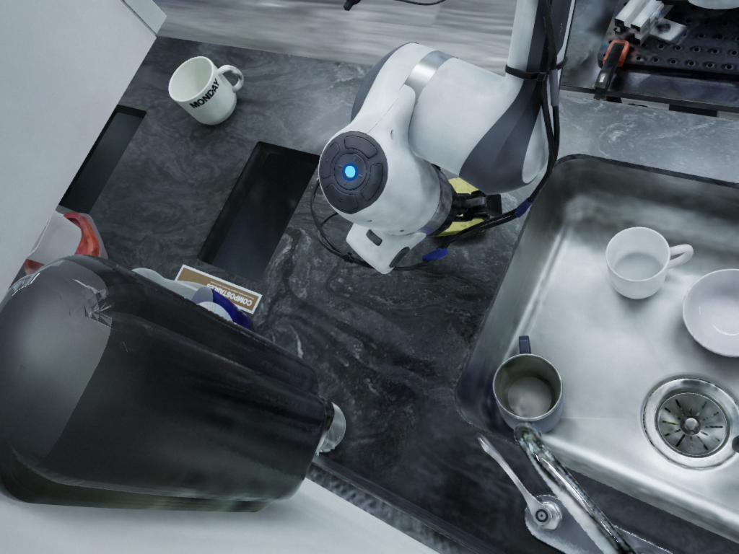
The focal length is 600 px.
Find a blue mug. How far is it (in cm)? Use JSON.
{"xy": [541, 392], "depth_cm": 83.7}
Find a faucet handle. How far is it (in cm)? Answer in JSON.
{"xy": [540, 516], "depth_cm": 62.4}
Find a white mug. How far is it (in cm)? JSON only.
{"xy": [631, 260], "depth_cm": 88.7}
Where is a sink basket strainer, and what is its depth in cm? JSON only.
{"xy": [701, 427], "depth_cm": 80.6}
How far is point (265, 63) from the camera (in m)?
1.128
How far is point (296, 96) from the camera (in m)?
1.067
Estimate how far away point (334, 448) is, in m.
0.798
